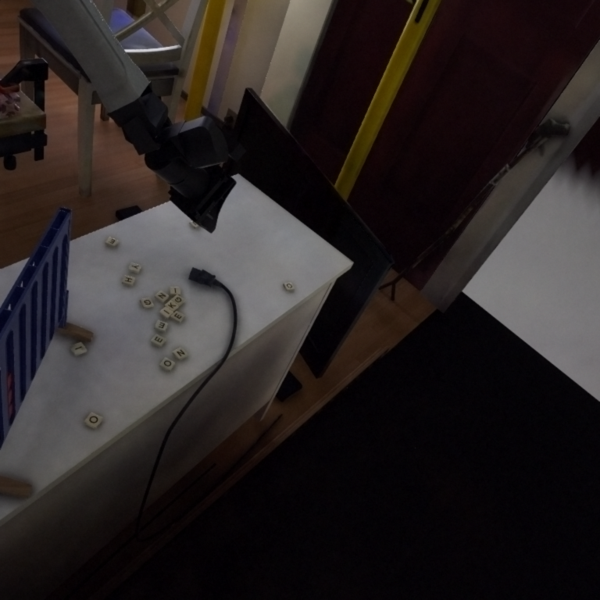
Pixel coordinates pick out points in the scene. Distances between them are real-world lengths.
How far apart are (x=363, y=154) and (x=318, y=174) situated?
425 mm

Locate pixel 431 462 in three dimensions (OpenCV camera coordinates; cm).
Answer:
(40.5, 50.1, 173.7)

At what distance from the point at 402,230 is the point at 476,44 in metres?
0.71

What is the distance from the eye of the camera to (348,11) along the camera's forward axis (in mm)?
2018

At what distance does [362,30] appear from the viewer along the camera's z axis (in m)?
2.02

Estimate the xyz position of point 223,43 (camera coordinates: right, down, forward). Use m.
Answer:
(-0.335, -1.117, 2.458)

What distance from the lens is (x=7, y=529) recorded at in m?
0.73

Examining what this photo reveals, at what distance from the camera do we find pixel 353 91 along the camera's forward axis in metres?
2.13

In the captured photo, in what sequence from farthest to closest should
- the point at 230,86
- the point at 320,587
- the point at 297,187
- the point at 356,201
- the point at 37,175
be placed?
the point at 230,86 > the point at 356,201 > the point at 37,175 > the point at 297,187 > the point at 320,587

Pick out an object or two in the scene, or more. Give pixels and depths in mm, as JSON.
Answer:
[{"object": "black power cable", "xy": [194, 275], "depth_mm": 1037}, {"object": "blue slatted rack", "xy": [48, 274], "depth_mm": 687}]

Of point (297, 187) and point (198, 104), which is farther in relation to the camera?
point (198, 104)

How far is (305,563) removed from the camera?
4.580 feet

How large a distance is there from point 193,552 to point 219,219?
2.549 feet

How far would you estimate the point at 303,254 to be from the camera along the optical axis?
1213 millimetres

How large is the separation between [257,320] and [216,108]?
6.106ft

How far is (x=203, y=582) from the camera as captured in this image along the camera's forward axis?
1288 millimetres

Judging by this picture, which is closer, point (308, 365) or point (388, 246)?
point (308, 365)

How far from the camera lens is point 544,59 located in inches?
66.61
